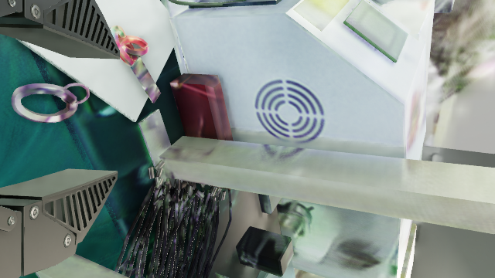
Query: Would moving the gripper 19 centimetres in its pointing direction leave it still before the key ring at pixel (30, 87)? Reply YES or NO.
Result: NO
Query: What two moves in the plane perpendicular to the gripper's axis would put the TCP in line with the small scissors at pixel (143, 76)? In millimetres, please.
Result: 48 millimetres to the left; 47 millimetres up
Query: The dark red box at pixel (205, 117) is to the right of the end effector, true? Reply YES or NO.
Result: YES
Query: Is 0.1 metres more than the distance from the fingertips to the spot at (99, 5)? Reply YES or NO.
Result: NO
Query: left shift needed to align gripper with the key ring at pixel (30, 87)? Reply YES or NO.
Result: YES
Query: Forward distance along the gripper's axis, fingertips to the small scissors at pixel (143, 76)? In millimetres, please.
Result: 219 millimetres
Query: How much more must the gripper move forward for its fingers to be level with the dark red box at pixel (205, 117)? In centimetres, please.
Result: 27.4 centimetres
